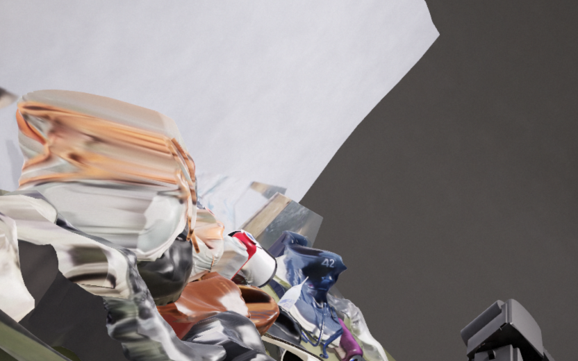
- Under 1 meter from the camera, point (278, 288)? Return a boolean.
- false
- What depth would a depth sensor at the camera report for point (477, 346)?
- 1.59 meters
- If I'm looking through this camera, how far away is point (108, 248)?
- 1.06 meters
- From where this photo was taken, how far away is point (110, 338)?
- 1.07 meters
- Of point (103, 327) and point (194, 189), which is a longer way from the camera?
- point (194, 189)
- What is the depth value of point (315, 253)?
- 2.09 meters
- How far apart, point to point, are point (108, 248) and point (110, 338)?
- 0.10 meters
